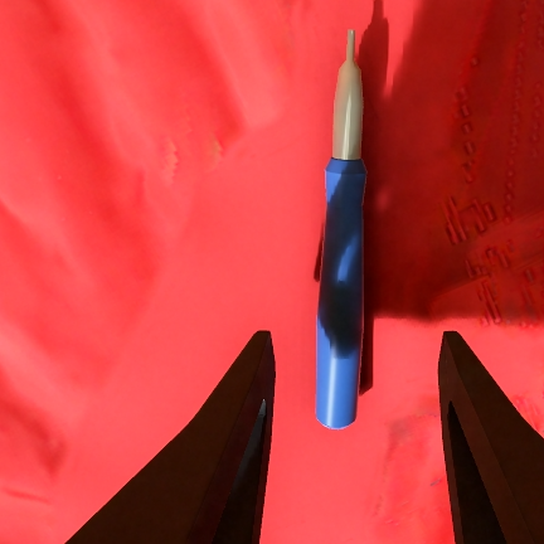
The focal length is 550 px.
How long is the blue screwdriver at <346, 362>? Reply in plain English.
=> Estimated 4 inches.
